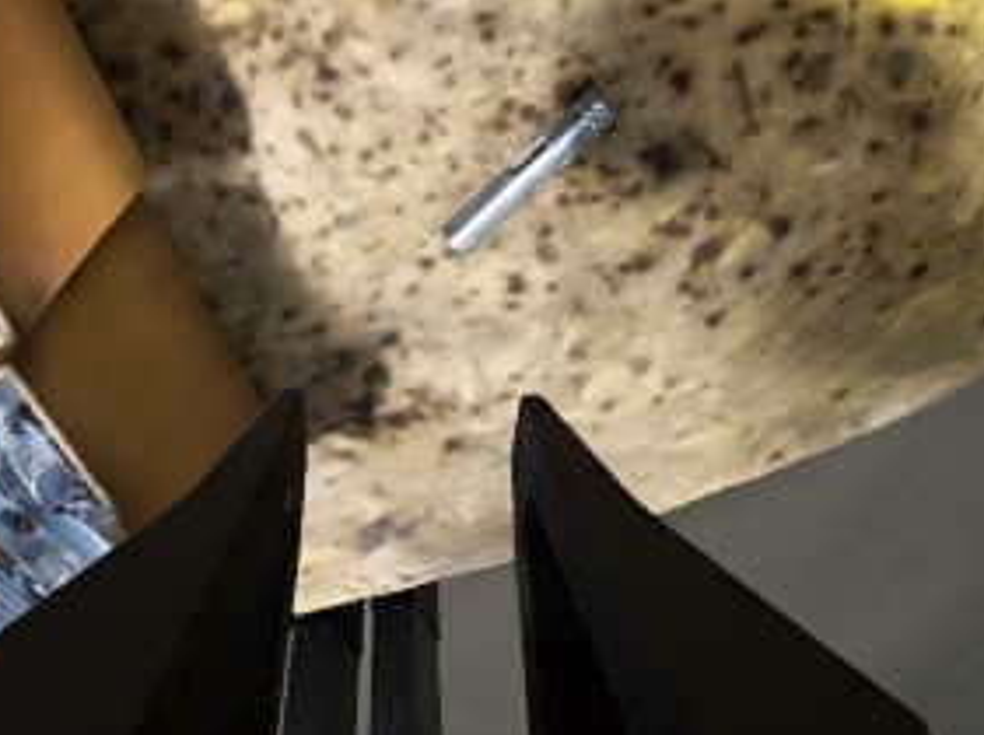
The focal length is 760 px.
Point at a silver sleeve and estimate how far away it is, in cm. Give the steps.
Pixel: (509, 187)
Edges: (450, 244), (602, 105)
Size in the image = √((602 - 450)² + (244 - 105)²) = 206 px
Actual size ≈ 6.9 cm
Distance = focal length · actual size / size in the image = 760 · 6.9 / 206 = 25.5 cm
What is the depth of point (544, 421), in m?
0.098
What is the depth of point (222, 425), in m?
0.261
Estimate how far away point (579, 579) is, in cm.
7.3
